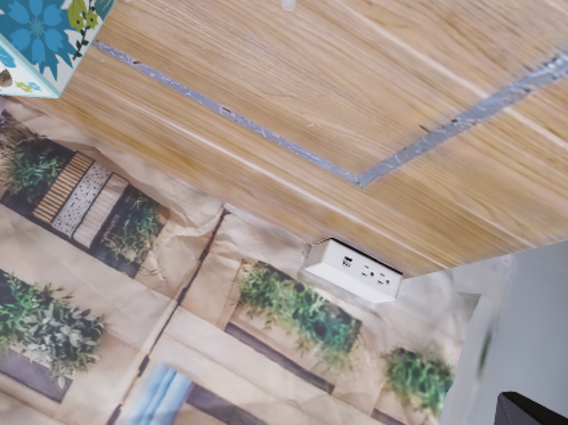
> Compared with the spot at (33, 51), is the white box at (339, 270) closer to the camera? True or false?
False.
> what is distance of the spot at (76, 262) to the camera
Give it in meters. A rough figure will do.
0.84 m.
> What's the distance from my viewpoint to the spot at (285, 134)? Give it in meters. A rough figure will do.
0.69 m.
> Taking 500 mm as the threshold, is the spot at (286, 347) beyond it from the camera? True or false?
True.
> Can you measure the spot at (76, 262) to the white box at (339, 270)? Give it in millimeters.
389 mm.
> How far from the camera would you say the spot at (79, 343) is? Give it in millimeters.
813 mm.
